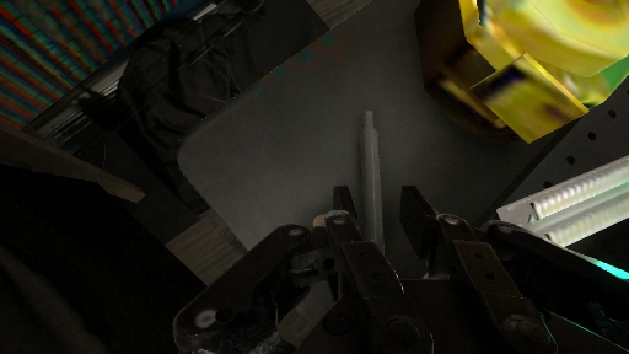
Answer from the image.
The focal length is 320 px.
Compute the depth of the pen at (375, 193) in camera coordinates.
Approximately 17.9 cm.
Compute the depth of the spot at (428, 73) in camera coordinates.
Approximately 20.3 cm.
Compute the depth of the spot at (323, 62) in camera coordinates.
Approximately 20.8 cm.
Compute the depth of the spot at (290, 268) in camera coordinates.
Approximately 12.2 cm.
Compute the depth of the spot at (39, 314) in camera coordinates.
Approximately 15.5 cm.
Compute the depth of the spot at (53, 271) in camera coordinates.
Approximately 17.2 cm.
